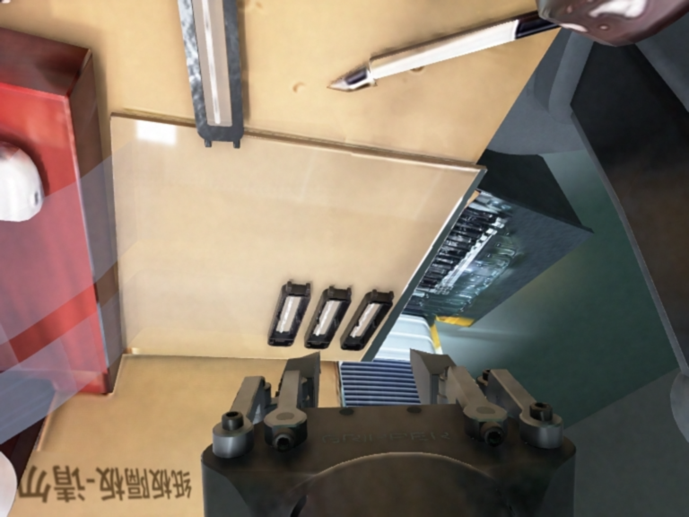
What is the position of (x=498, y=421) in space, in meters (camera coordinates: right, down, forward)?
(0.038, 0.040, 0.112)

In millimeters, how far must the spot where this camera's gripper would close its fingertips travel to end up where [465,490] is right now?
153

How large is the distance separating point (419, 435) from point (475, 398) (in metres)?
0.020

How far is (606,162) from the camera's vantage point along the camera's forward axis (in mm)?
689

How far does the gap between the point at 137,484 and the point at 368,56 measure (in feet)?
1.559

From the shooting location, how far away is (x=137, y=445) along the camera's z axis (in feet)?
1.638

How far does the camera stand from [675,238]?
523 millimetres

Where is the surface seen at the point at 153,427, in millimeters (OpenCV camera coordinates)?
(-219, 194, 516)

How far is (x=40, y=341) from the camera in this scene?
0.426m

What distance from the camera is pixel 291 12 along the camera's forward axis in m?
0.269

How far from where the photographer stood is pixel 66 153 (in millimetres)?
270

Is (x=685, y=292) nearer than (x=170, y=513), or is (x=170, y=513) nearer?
(x=170, y=513)

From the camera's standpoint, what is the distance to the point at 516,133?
0.945 m

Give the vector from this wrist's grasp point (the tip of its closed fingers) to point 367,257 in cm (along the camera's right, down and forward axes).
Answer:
(1.3, -5.0, 22.1)

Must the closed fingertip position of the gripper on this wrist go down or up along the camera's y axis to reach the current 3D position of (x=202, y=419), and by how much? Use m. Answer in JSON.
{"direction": "down", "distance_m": 0.144}

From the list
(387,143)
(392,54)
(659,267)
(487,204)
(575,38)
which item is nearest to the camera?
(392,54)

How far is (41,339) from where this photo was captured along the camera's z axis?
0.424 m

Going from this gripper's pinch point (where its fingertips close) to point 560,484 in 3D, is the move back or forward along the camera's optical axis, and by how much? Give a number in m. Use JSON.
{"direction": "back", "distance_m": 0.126}

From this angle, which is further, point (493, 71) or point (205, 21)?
point (493, 71)

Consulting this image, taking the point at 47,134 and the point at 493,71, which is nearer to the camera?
the point at 47,134

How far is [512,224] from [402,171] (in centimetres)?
79.4

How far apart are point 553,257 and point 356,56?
1062 mm

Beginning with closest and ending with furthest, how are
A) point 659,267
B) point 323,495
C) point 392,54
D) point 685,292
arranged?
point 323,495
point 392,54
point 685,292
point 659,267

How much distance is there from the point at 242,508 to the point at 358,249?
34.9 centimetres

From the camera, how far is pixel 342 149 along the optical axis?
0.345 meters

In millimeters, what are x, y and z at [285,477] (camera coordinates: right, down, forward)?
(-13, 49, 99)

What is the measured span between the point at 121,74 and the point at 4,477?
1.085 feet
